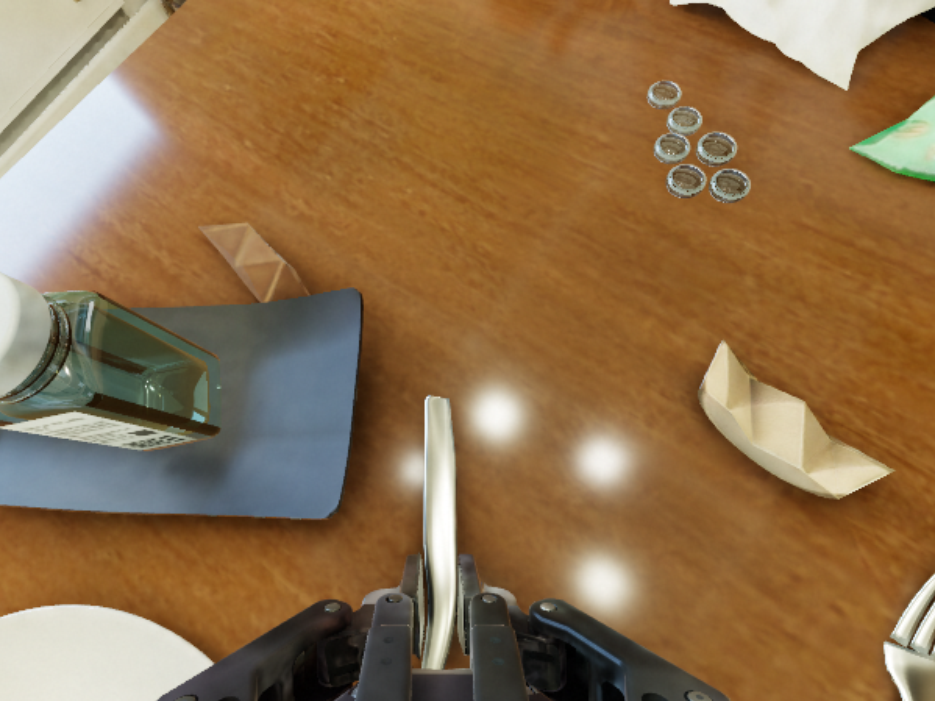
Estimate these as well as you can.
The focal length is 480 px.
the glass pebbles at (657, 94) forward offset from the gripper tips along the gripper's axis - 0.068 m.
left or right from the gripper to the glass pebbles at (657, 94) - Right.
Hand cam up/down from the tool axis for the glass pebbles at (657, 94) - Up.
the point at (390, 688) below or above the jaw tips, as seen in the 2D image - Below.
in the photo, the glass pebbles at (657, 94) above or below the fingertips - Above.
